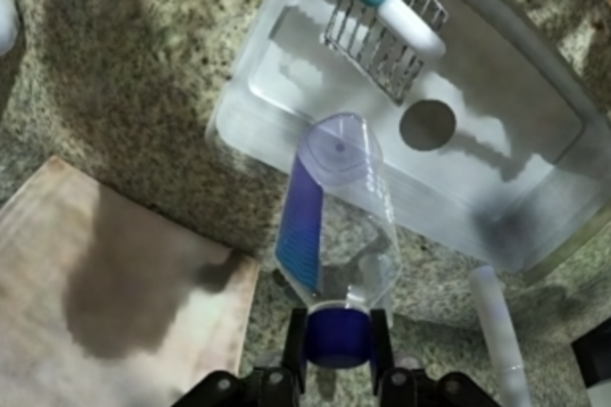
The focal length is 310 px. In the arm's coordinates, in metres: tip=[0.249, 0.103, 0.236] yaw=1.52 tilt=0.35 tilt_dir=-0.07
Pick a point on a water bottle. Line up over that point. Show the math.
Water bottle: at (344, 185)
Going straight down, the gripper lands at: (341, 150)
Offset right in the picture ~ 0.002 m
Offset up in the picture ~ 0.036 m (measured parallel to the ground, though from here the point appears below the landing spot)
Picture right, in the arm's axes = (cos(yaw), sin(yaw)) = (cos(1.52), sin(1.52)) = (0.051, 0.999)
Picture up, in the arm's axes = (-sin(yaw), cos(yaw)) = (-0.999, 0.051)
Move = offset right * picture right + offset up * picture up = 0.002 * (0.051, 0.999) + 0.036 * (-0.999, 0.051) = (-0.036, 0.004) m
Target = tip + move = (0.249, 0.103) + (-0.036, 0.004) = (0.213, 0.107) m
Distance to move = sqrt((-0.036)**2 + 0.004**2) = 0.036 m
Lined up to begin with (within 0.02 m)? 0.036 >= 0.02, so no
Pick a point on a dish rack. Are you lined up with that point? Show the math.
Dish rack: at (395, 100)
Going straight down, the gripper lands at: (341, 150)
Offset right in the picture ~ 0.060 m
Offset up in the picture ~ 0.002 m
Picture right, in the arm's axes = (cos(yaw), sin(yaw)) = (cos(1.52), sin(1.52)) = (0.051, 0.999)
Picture up, in the arm's axes = (-sin(yaw), cos(yaw)) = (-0.999, 0.051)
Move = offset right * picture right + offset up * picture up = 0.060 * (0.051, 0.999) + 0.002 * (-0.999, 0.051) = (0.001, 0.060) m
Target = tip + move = (0.249, 0.103) + (0.001, 0.060) = (0.250, 0.163) m
Distance to move = sqrt(0.001**2 + 0.060**2) = 0.060 m
Lined up (within 0.02 m)? 0.060 >= 0.02, so no
